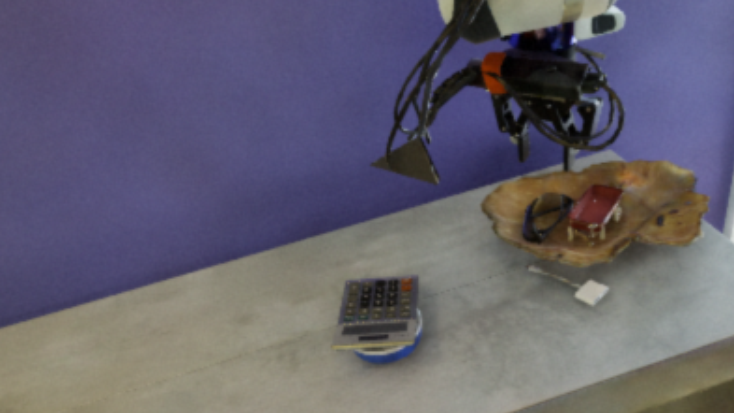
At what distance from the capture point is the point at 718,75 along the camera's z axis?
1182 mm

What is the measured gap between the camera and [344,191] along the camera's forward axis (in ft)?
3.529

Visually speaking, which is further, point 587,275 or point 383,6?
point 383,6

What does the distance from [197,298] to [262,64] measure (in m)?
0.362

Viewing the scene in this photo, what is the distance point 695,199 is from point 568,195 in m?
0.179

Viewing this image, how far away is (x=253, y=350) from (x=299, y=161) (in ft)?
1.007

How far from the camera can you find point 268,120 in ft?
3.203

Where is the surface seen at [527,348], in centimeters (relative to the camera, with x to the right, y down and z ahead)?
(19.7, 17.4, 79.5)

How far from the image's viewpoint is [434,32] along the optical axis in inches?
38.71

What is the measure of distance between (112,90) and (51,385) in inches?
16.06

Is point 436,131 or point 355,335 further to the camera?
point 436,131

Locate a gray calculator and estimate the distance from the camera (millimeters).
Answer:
(389, 301), 836 millimeters

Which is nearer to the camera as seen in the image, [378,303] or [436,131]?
[378,303]

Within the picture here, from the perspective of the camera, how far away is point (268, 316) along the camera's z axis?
92.6 centimetres

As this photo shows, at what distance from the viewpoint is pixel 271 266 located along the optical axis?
1024mm

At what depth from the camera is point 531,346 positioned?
0.797 meters

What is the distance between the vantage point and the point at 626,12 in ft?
3.481

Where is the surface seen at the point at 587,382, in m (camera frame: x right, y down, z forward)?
(0.252, 0.201, 0.738)

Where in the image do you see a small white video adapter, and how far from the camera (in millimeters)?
[598,292], 841 millimeters
